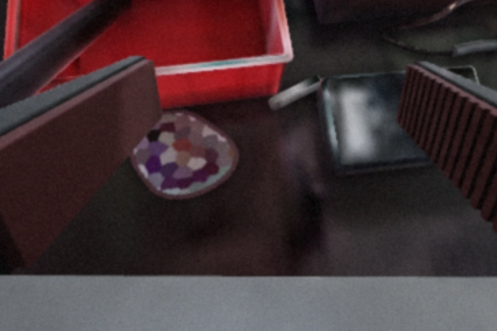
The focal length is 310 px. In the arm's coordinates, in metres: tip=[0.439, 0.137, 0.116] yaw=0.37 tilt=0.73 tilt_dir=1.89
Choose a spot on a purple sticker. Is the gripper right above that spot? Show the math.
Purple sticker: at (194, 164)
Going straight down, the gripper lands at: (271, 138)
Gap right in the picture ≈ -0.049 m
Gap up in the picture ≈ -0.019 m
Picture right, in the arm's axes = (cos(yaw), sin(yaw)) = (cos(0.37), sin(0.37)) = (0.932, 0.362)
Picture up, in the arm's axes = (-sin(yaw), cos(yaw)) = (-0.362, 0.932)
Move = gap right × picture right + gap up × picture up = -0.049 × (0.932, 0.362) + (-0.019) × (-0.362, 0.932) = (-0.039, -0.035) m
Target = tip + move = (0.439, 0.137) + (-0.039, -0.035) = (0.400, 0.102) m
Length of the move = √((-0.039)² + (-0.035)²) = 0.052 m
Lined up (within 0.02 m)? 0.052 ≥ 0.02, so no
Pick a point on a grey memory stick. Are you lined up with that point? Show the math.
Grey memory stick: at (297, 91)
Going straight down, the gripper lands at: (271, 138)
Gap right in the picture ≈ 0.017 m
Gap up in the picture ≈ 0.029 m
Picture right, in the arm's axes = (cos(yaw), sin(yaw)) = (cos(0.37), sin(0.37)) = (0.932, 0.362)
Picture up, in the arm's axes = (-sin(yaw), cos(yaw)) = (-0.362, 0.932)
Move = gap right × picture right + gap up × picture up = 0.017 × (0.932, 0.362) + 0.029 × (-0.362, 0.932) = (0.005, 0.033) m
Target = tip + move = (0.439, 0.137) + (0.005, 0.033) = (0.444, 0.170) m
Length of the move = √(0.005² + 0.033²) = 0.033 m
Lined up (within 0.02 m)? 0.033 ≥ 0.02, so no
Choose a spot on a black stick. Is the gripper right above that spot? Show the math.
Black stick: at (78, 27)
Going straight down, the gripper lands at: (271, 138)
Gap right in the picture ≈ -0.104 m
Gap up in the picture ≈ 0.042 m
Picture right, in the arm's axes = (cos(yaw), sin(yaw)) = (cos(0.37), sin(0.37)) = (0.932, 0.362)
Picture up, in the arm's axes = (-sin(yaw), cos(yaw)) = (-0.362, 0.932)
Move = gap right × picture right + gap up × picture up = -0.104 × (0.932, 0.362) + 0.042 × (-0.362, 0.932) = (-0.112, 0.001) m
Target = tip + move = (0.439, 0.137) + (-0.112, 0.001) = (0.327, 0.138) m
Length of the move = √((-0.112)² + 0.001²) = 0.112 m
Lined up (within 0.02 m)? 0.112 ≥ 0.02, so no
